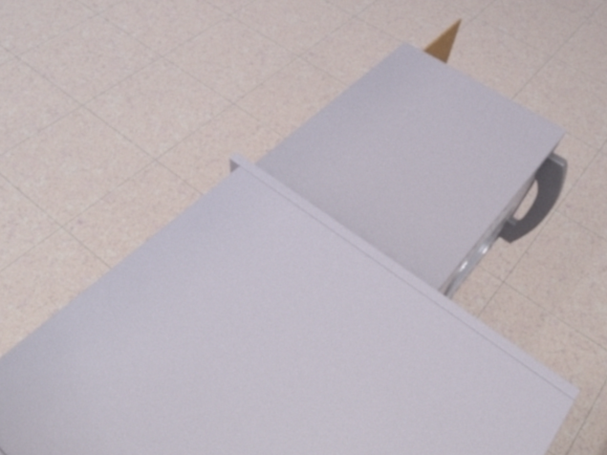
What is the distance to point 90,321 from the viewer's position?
35.5cm

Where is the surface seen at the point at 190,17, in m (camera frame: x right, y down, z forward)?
(-0.375, -0.697, 1.936)

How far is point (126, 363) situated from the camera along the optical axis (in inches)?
13.42

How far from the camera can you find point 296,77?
1.799 metres

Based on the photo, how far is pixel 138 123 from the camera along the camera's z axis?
5.363ft

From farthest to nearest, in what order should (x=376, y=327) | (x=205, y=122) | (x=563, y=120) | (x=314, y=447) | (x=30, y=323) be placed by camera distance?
1. (x=563, y=120)
2. (x=205, y=122)
3. (x=30, y=323)
4. (x=376, y=327)
5. (x=314, y=447)

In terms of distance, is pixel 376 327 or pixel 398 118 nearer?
pixel 376 327

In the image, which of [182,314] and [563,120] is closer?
[182,314]

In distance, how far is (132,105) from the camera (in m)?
1.675

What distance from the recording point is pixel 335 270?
0.390 metres

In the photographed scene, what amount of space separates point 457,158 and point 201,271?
253mm

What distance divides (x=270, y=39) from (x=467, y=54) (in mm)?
658

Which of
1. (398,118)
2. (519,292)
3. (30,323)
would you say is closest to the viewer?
(398,118)

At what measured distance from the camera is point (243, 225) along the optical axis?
407 millimetres

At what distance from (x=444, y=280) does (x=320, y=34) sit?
1654mm

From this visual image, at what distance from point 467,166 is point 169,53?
1.523 m

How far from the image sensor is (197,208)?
1.353ft

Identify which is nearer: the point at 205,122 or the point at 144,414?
the point at 144,414

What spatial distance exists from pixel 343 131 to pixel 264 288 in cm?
19.3

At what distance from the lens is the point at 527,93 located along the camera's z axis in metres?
1.838

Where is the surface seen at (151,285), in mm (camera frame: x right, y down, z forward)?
(-99, 38, 373)

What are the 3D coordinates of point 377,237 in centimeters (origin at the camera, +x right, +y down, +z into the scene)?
(5.8, 0.8, 44.6)

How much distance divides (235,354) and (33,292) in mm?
1113
